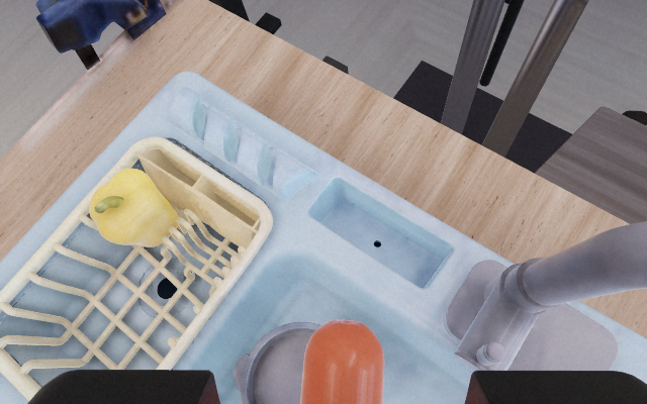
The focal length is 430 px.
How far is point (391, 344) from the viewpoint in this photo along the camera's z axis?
1.015ft

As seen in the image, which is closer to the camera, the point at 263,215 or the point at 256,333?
the point at 263,215

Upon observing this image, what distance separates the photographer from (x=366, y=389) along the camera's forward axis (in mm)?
129

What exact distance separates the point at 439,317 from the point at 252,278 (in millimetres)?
123

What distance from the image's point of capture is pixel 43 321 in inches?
13.06

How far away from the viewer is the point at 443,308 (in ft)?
0.871

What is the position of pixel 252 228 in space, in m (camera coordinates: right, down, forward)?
(-0.048, 0.018, 0.292)

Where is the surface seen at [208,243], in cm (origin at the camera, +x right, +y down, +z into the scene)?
(-9.5, 3.5, 35.5)

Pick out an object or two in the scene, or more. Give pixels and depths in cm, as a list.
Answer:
- yellow dish rack (190, 203): 32.6 cm
- yellow bell pepper (121, 220): 27.9 cm
- grey toy faucet knob (497, 349): 17.6 cm
- grey toy faucet spout (559, 285): 16.5 cm

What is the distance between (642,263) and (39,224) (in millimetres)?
358

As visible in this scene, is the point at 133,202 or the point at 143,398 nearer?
the point at 143,398

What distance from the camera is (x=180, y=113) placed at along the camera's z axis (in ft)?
1.040

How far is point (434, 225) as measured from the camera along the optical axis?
28.4cm

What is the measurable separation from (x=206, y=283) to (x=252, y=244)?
83 millimetres

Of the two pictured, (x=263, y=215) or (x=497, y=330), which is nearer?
(x=497, y=330)

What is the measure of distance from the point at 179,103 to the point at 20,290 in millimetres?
172

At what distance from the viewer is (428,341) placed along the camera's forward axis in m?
0.272

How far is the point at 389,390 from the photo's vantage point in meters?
0.303
